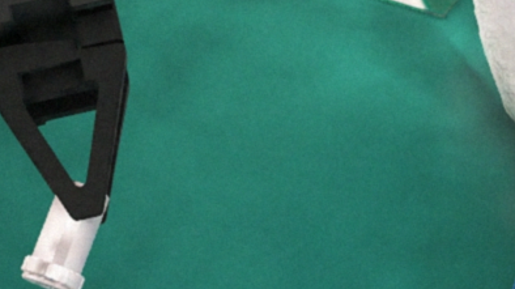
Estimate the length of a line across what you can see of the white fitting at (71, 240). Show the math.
Actual span: about 2.4 cm
Opposite edges: (42, 230), (91, 247)
Apparent span = sqrt((91 - 42)^2 + (247 - 230)^2) = 52 px
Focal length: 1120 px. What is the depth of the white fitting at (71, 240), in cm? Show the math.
Distance = focal length * actual span / apparent span = 1120 * 2.4 / 52 = 51.7 cm
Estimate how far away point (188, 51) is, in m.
0.82
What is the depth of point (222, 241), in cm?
65.3
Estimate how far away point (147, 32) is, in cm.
84.0
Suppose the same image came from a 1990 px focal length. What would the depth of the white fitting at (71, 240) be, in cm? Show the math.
Distance = focal length * actual span / apparent span = 1990 * 2.4 / 52 = 91.8 cm
